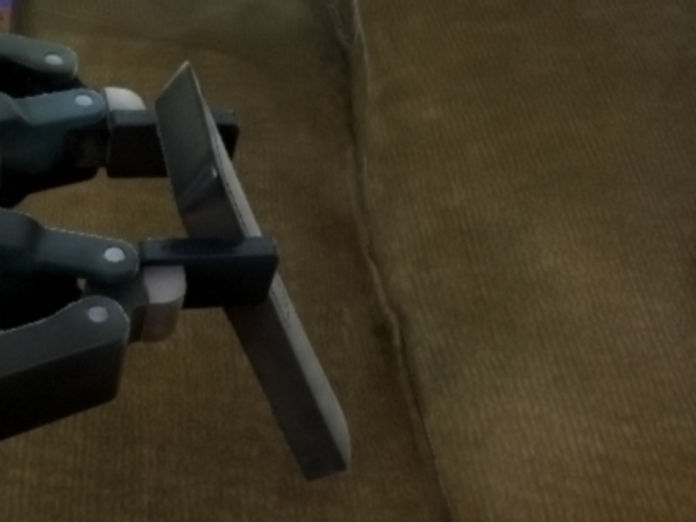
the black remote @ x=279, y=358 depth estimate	296 millimeters
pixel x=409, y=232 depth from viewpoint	490 millimeters
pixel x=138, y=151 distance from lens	276 millimeters
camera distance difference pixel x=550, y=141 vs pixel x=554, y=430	94 millimeters
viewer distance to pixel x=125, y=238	475 millimeters
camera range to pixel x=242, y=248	247 millimeters
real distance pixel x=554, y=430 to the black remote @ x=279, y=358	170 millimeters
